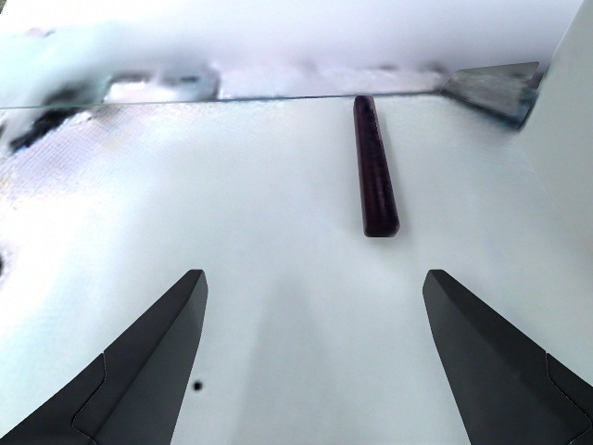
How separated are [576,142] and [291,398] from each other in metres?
0.158

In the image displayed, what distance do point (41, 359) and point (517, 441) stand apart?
0.151 m

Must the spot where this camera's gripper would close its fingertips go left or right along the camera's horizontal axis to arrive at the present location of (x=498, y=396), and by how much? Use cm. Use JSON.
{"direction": "right", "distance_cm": 3.8}

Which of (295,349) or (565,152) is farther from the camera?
(565,152)

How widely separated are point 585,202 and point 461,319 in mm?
108

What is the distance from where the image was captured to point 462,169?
167 millimetres

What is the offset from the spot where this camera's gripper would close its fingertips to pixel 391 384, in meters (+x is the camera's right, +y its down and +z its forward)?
(0.028, 0.040, 0.014)

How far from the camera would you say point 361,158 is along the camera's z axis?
0.514 feet

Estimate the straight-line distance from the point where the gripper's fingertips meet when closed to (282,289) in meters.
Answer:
0.035

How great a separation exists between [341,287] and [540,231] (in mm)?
98

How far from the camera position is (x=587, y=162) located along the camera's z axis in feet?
0.437

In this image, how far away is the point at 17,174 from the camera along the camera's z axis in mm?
164

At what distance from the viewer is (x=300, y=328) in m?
0.126

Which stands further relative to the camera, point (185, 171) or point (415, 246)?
point (185, 171)

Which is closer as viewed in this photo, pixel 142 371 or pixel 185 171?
pixel 142 371

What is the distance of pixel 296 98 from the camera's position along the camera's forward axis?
19.5cm

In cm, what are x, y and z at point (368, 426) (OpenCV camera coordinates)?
(2.5, 7.0, 11.0)

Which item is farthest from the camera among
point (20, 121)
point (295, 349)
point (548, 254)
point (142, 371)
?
point (20, 121)

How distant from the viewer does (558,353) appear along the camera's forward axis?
0.399ft

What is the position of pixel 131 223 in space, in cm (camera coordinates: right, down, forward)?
(-7.7, 0.1, 15.0)

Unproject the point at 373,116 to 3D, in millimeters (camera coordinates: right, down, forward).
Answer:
(41, -56, 170)

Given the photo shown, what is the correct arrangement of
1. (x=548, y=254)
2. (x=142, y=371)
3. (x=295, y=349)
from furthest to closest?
1. (x=548, y=254)
2. (x=295, y=349)
3. (x=142, y=371)

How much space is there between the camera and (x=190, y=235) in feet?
0.482

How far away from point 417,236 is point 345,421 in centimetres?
8.2

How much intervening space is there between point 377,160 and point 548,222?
0.085m

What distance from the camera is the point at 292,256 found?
142 millimetres

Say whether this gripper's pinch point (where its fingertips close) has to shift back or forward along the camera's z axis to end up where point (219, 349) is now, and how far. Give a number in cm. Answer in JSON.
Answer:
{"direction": "forward", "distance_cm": 1.9}
